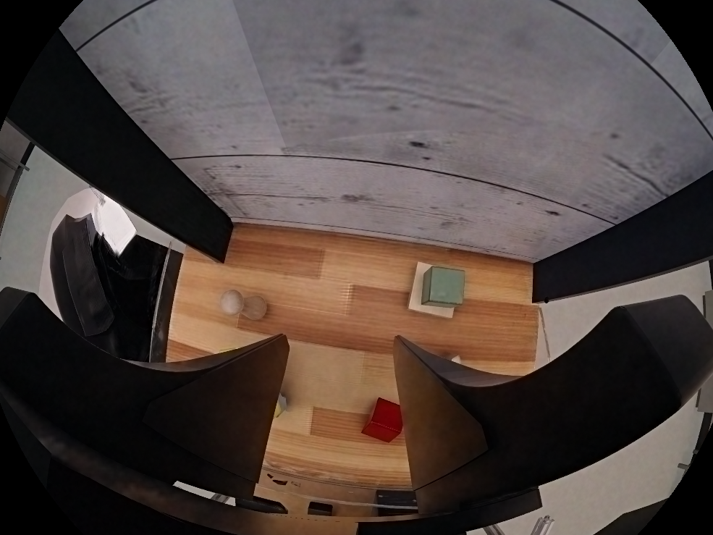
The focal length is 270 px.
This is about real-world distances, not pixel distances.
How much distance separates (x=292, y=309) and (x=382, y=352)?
92mm

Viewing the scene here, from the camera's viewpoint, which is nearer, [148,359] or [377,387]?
[377,387]

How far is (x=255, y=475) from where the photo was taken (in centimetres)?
7.3

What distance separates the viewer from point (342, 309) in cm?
24.0

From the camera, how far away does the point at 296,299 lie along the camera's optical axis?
242 mm

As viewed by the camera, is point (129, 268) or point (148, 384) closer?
point (148, 384)

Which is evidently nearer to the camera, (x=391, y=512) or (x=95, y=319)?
(x=95, y=319)

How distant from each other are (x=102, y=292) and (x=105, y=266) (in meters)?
0.053

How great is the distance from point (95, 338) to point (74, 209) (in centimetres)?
33.6

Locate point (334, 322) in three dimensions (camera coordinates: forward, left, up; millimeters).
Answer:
(237, 20, -50)

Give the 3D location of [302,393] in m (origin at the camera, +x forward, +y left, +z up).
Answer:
(0.222, 0.050, -0.116)

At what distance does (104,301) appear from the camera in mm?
247

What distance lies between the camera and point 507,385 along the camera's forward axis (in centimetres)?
3.0

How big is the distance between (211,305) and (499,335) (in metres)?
0.291

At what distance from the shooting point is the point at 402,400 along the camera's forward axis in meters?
0.099

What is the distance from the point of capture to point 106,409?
0.080 feet

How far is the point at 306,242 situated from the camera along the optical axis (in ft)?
0.835
